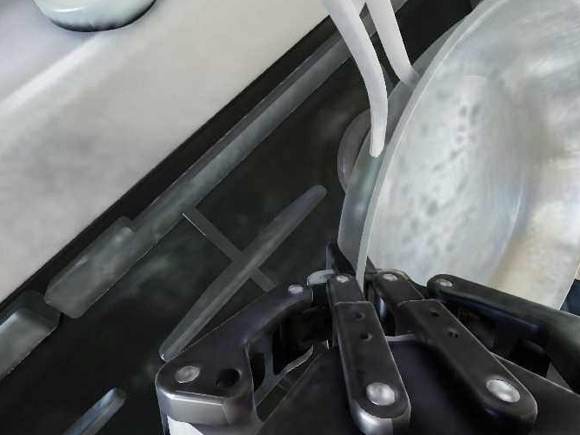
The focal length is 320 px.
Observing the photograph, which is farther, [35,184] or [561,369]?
[35,184]

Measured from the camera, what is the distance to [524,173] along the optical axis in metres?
0.27

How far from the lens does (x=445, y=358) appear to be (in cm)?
7.8

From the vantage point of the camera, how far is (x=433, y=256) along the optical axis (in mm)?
231

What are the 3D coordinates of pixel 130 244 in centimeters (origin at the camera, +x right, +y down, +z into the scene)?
(-7.8, 1.3, 16.0)

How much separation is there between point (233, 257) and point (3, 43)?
0.470ft

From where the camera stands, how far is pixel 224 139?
18.2 centimetres

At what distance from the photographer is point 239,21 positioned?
0.17 meters

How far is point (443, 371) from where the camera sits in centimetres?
7.9

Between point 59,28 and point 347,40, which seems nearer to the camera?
point 347,40

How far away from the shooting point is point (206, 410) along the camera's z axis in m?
0.07

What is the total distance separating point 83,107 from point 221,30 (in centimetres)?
7.6

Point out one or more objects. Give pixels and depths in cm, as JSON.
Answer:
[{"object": "frying pan", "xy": [427, 184], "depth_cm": 20.7}, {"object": "grate", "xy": [85, 284], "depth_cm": 15.4}]

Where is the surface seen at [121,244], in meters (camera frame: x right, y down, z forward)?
(-0.082, 0.013, 0.158)

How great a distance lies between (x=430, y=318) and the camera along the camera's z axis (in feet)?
0.30

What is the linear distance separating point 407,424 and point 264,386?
0.05 metres

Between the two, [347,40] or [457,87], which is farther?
[457,87]

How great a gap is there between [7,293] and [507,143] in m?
0.32
